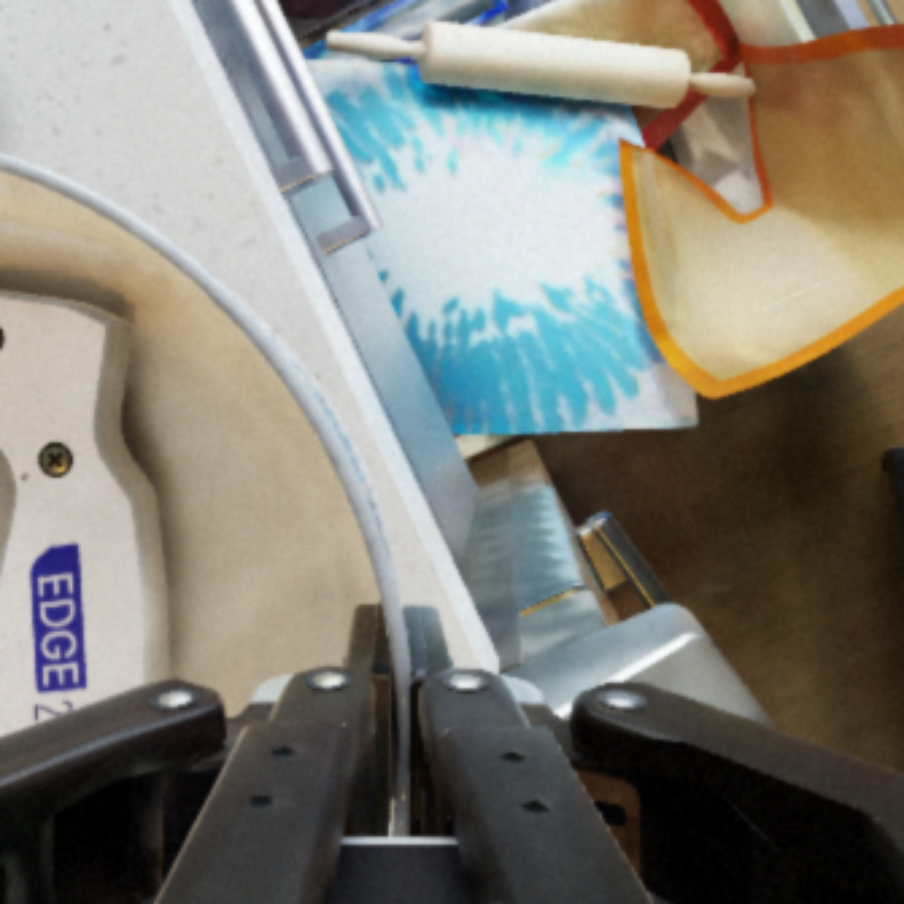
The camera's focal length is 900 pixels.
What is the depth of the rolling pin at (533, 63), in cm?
93.3
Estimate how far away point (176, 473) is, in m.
0.197
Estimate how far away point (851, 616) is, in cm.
109.7
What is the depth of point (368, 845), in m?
0.084
